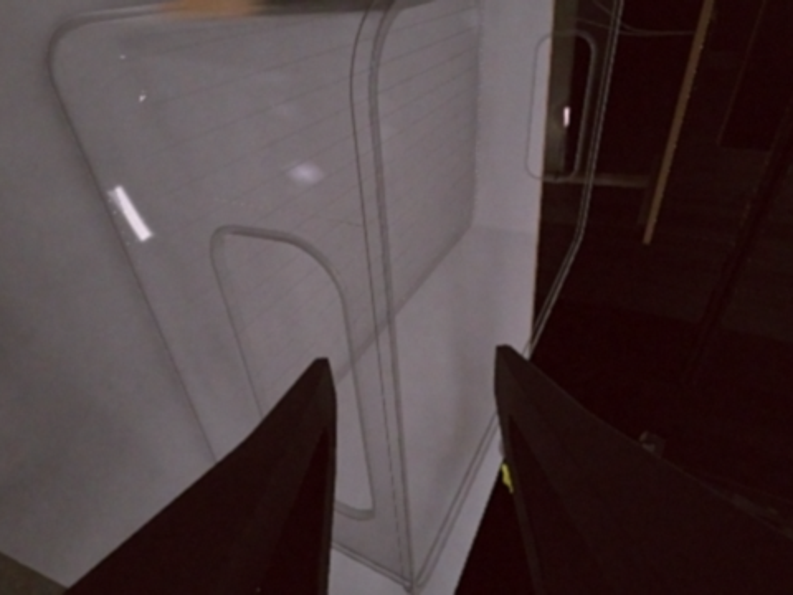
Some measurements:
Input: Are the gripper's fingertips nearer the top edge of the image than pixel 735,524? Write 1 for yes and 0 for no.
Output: 1
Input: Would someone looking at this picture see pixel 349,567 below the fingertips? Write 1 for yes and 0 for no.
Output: 1
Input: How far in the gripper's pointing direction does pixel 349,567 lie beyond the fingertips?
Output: 65 mm
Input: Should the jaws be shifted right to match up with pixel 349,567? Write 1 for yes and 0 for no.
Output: 0
